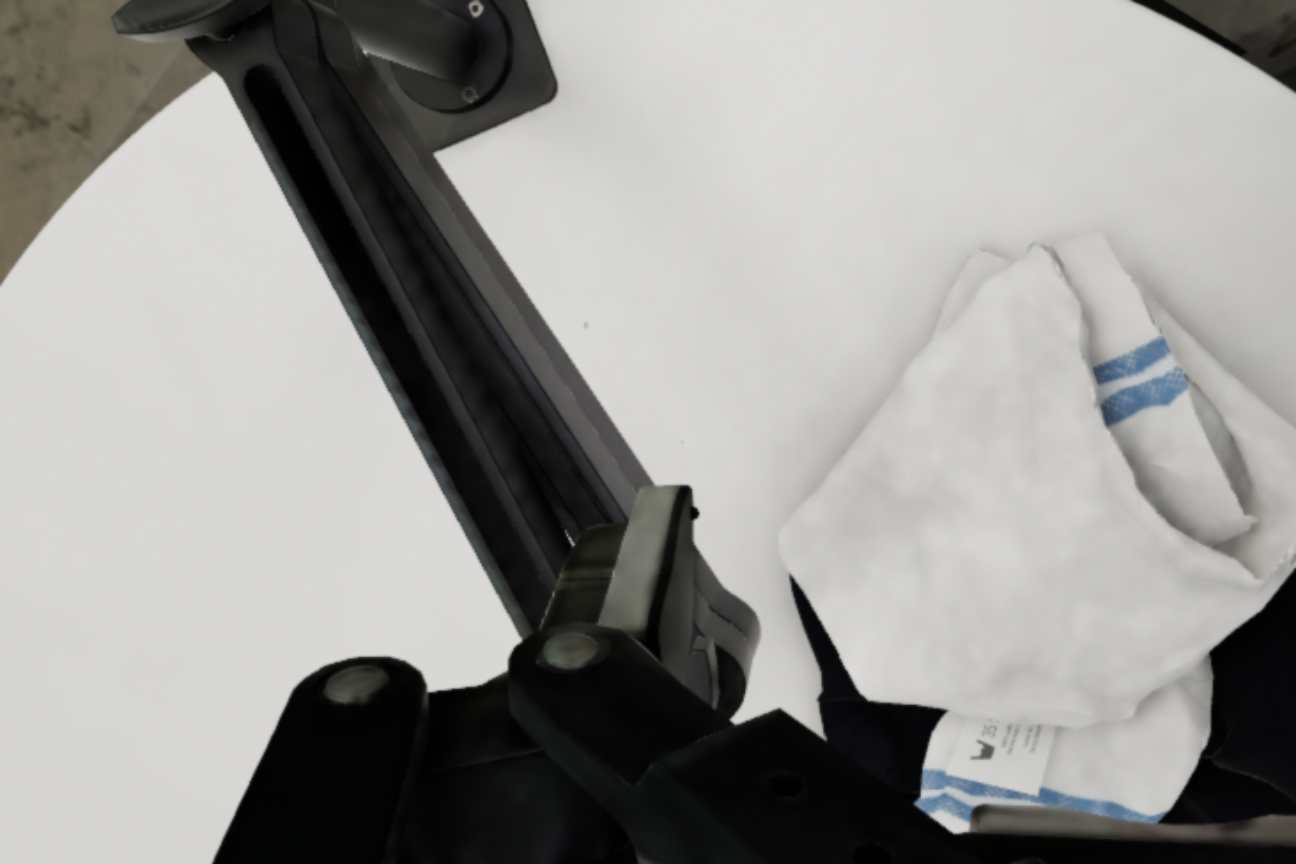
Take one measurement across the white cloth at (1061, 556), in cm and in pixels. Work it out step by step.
Physical size ≈ 16.4 cm
Opposite edges: (869, 423), (1210, 659)
Size in the image = √((1210 − 869)² + (659 − 423)²) = 415 px
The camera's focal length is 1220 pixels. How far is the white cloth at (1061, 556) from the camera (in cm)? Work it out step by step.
Distance from the camera = focal length × physical size ÷ size in the image = 1220 × 16.4 ÷ 415 = 48.2 cm
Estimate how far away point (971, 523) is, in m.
0.493
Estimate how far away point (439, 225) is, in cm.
34.8
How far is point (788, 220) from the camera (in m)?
0.548
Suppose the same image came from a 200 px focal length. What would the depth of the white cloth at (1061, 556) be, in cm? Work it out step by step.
Distance from the camera = focal length × physical size ÷ size in the image = 200 × 16.4 ÷ 415 = 7.9 cm
